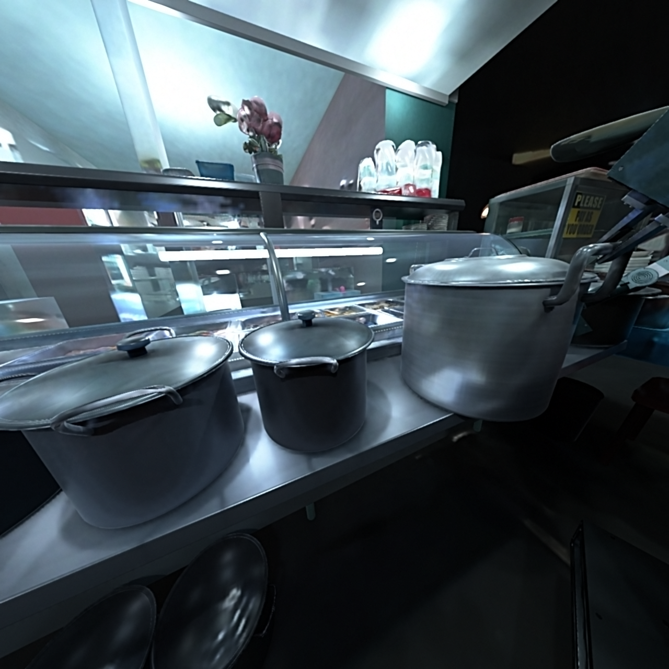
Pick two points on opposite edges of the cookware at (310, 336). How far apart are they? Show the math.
Actual span ≈ 27.8 cm
Opposite edges: (238, 342), (373, 331)
Apparent span = √((373 - 238)² + (342 - 331)²) = 135 px
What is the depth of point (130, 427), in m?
0.248
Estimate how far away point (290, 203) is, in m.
0.920
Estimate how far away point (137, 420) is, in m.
0.250
